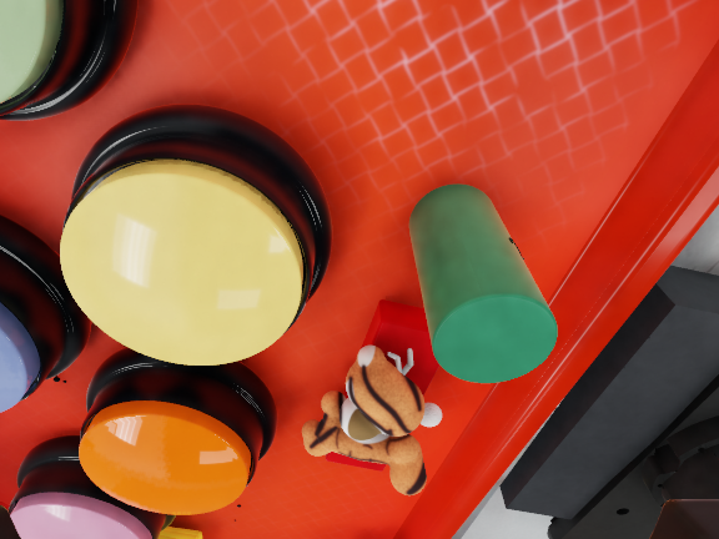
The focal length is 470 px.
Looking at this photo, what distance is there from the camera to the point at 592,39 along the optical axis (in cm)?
13.3

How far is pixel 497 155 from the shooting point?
0.496ft

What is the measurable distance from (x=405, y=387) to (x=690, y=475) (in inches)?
5.03

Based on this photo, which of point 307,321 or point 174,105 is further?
point 307,321

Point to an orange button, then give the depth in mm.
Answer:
(165,461), 179 mm

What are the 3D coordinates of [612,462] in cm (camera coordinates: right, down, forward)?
(11.6, 8.9, 22.9)

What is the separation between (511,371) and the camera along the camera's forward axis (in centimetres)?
12.0

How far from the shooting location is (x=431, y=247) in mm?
134

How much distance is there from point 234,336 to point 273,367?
0.06 metres

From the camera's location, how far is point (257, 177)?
126 millimetres

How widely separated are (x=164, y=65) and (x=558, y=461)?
0.23m

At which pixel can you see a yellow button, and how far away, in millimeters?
[160,223], 119 millimeters

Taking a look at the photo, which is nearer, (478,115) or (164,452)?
(478,115)

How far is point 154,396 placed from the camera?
6.86 inches

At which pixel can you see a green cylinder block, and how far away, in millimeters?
(486, 316), 110 millimeters

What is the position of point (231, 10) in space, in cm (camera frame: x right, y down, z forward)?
(-3.5, -7.1, 12.6)

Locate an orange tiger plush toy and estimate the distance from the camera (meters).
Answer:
[372,429], 0.178 meters

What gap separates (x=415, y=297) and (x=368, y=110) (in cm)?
7.4

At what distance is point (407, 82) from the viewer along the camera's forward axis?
0.14 metres

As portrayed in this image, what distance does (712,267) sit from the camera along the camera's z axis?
0.21 metres

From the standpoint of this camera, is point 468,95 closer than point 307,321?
Yes
